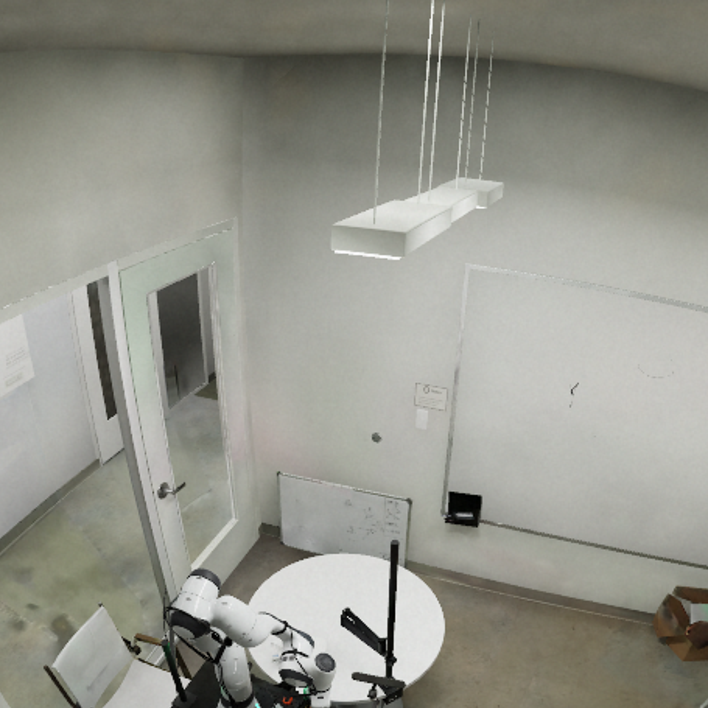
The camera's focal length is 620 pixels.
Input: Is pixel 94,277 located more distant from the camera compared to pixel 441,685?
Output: No
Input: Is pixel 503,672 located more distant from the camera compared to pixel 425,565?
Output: No
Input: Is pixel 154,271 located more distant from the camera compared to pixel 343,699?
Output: Yes
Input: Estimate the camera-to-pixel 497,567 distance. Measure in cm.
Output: 354
